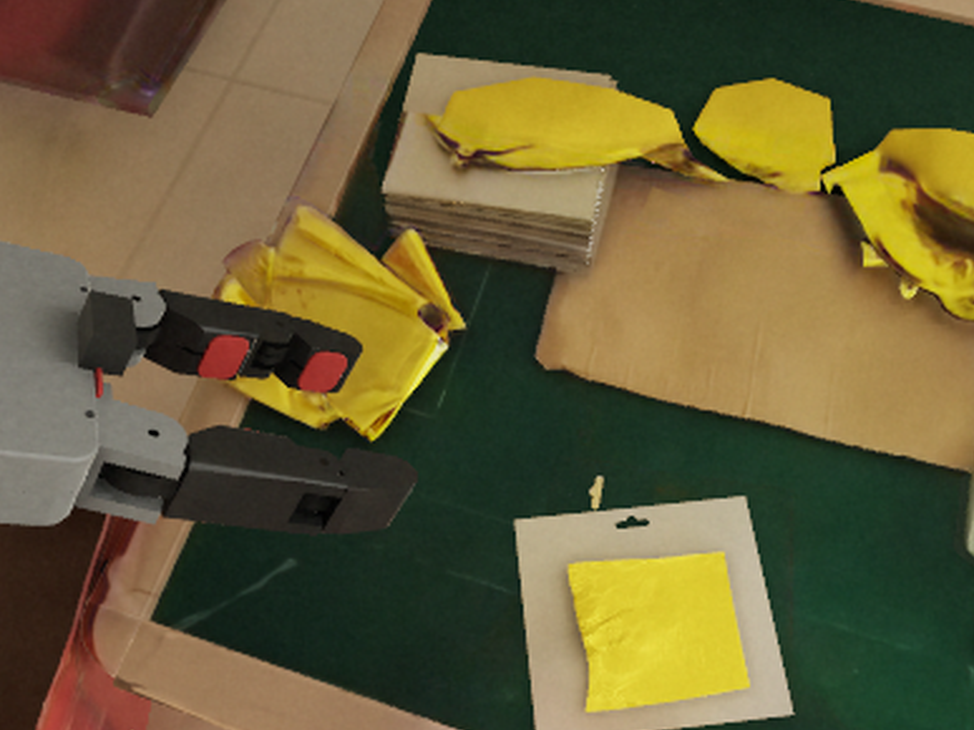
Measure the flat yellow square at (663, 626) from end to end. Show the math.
True size ≈ 12.0 cm
Edges: (583, 638), (734, 617)
Apparent size = sqrt((734 - 583)^2 + (638 - 617)^2) = 152 px
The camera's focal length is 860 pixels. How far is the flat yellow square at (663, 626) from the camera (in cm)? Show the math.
Depth = focal length * true size / apparent size = 860 * 12.0 / 152 = 67.9 cm
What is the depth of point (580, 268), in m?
0.806
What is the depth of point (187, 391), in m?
1.519
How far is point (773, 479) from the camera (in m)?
0.723
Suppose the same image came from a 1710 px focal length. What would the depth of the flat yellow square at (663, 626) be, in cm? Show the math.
Depth = focal length * true size / apparent size = 1710 * 12.0 / 152 = 135.0 cm
